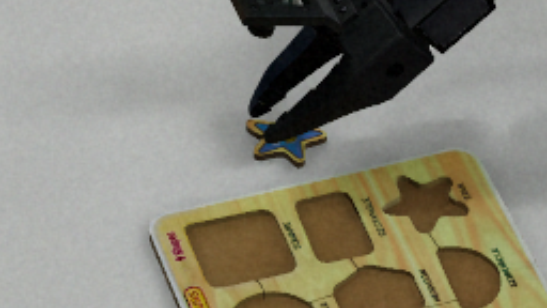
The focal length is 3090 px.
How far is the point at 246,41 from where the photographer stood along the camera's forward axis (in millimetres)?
1755

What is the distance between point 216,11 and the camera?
177.4 centimetres

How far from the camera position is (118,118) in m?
1.706

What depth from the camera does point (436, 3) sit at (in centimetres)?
157.6

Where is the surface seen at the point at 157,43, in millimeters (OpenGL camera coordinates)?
(-66, 62, -1753)

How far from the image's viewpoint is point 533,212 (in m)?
1.653

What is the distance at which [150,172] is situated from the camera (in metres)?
1.675

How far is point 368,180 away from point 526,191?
3.36 inches

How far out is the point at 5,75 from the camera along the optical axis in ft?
5.683

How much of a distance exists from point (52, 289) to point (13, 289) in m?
0.020

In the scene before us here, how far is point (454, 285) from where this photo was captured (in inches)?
63.29

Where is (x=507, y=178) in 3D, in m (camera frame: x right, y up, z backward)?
(0.126, -0.013, -1.672)

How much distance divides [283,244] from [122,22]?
206 mm

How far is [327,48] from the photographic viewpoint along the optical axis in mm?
1636

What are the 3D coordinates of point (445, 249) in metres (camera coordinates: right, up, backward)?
(0.090, -0.050, -1.625)
